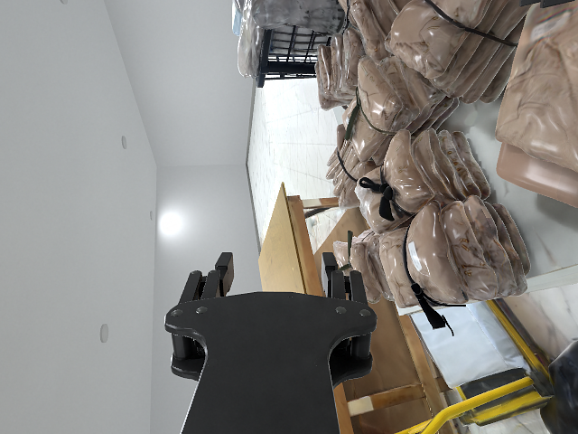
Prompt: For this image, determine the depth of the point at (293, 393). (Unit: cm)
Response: 8.7 centimeters.

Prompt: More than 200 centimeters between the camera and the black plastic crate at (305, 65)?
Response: No.

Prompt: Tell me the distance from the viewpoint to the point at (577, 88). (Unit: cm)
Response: 24.7 centimeters.

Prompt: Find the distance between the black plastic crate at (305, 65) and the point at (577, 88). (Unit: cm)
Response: 69.6 centimeters.

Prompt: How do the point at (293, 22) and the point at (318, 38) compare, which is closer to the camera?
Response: The point at (293, 22).

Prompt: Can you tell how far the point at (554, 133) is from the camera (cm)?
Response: 27.0 centimeters.

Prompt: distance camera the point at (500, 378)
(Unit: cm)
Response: 133.4 centimeters.

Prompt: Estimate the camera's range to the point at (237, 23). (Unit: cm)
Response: 85.7 centimeters.

